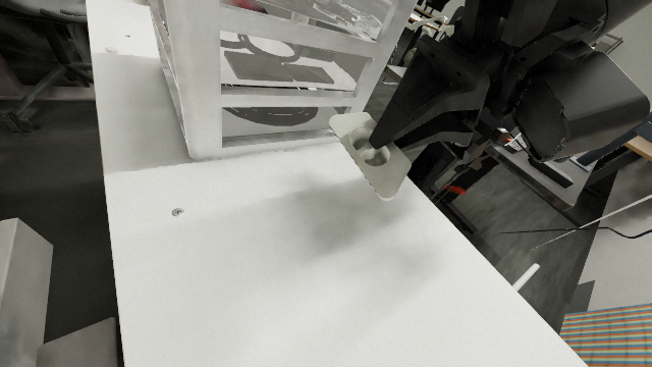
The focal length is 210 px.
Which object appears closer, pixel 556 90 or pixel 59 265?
pixel 556 90

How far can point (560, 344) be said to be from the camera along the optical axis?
198 millimetres

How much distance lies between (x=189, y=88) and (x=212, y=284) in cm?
13.4

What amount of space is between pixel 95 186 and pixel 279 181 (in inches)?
45.70

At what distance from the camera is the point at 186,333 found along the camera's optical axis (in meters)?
0.119

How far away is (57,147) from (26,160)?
0.349 ft

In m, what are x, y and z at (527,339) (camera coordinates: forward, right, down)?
(0.189, 0.177, 0.138)

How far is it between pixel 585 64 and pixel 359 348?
0.703ft

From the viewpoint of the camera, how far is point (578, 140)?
4.70 inches

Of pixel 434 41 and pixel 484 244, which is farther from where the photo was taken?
pixel 484 244

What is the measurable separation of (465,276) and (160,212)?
0.897 ft

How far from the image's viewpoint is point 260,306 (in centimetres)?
13.9

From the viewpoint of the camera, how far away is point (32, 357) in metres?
0.548

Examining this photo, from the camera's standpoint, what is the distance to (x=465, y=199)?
69.68 inches

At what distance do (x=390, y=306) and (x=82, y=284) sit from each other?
3.357 feet

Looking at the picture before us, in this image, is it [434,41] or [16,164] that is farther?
[16,164]

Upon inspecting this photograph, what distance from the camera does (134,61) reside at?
259 millimetres

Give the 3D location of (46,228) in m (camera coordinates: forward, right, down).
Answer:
(0.761, -0.992, 0.161)

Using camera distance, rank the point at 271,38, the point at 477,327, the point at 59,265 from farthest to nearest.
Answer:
the point at 59,265 > the point at 477,327 > the point at 271,38

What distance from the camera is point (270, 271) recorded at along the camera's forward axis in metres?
0.155

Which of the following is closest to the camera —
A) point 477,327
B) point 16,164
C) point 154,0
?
point 477,327

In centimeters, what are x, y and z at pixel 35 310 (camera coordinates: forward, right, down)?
(59.3, -80.4, 35.1)

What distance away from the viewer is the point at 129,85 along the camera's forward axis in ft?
0.757
